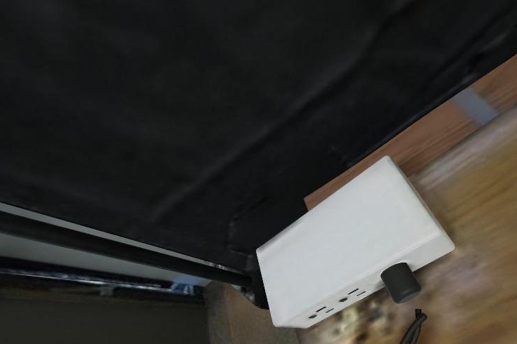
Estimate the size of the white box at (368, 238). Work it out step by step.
True size ~ 13.8 cm
Edge pixels: (269, 308), (423, 200)
Apparent size = sqrt((423 - 269)**2 + (308 - 200)**2) = 188 px
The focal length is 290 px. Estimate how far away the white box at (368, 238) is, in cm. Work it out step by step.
Depth = focal length * true size / apparent size = 290 * 13.8 / 188 = 21.3 cm
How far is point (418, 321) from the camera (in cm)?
17.2
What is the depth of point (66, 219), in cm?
31.4
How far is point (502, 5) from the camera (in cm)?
22.9
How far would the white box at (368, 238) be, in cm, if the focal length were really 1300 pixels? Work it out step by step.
Depth = focal length * true size / apparent size = 1300 * 13.8 / 188 = 95.4 cm
